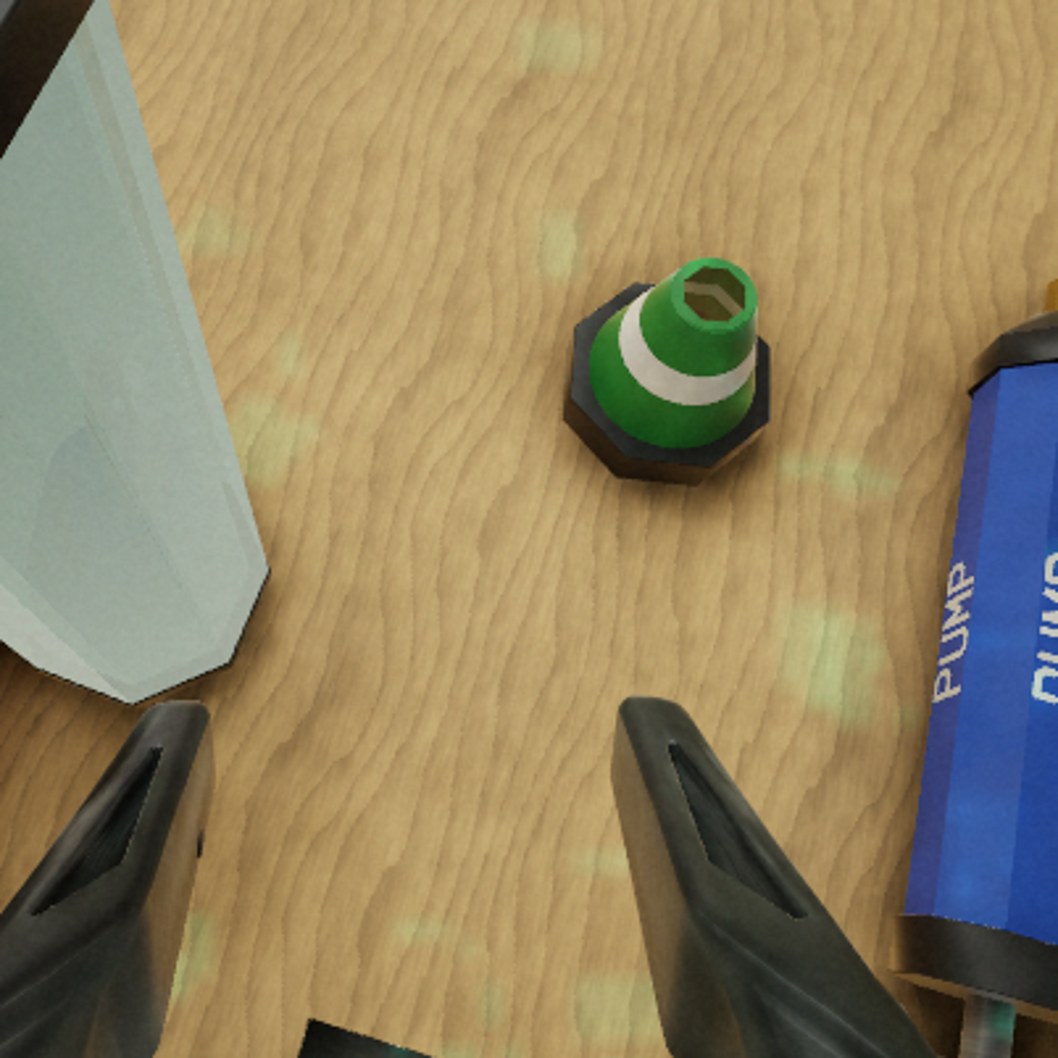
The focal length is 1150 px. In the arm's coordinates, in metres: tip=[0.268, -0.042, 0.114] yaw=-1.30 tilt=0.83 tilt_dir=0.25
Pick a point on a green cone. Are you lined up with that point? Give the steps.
Green cone: at (690, 348)
Where the gripper would land if lowered vertically: (398, 813)
Offset right in the image ≈ 0.042 m
Offset up in the image ≈ 0.064 m
Image right, in the arm's axes = (cos(yaw), sin(yaw)) = (cos(-1.30), sin(-1.30)) = (0.267, -0.964)
Image up, in the arm's axes = (-sin(yaw), cos(yaw)) = (0.964, 0.267)
Move = offset right × image right + offset up × image up = 0.042 × (0.267, -0.964) + 0.064 × (0.964, 0.267) = (0.073, -0.023) m
New position = tip + move = (0.268, -0.042) + (0.073, -0.023) = (0.341, -0.065) m
Length of the move = √(0.073² + (-0.023)²) = 0.077 m
Lined up (within 0.02 m)? 0.077 ≥ 0.02, so no
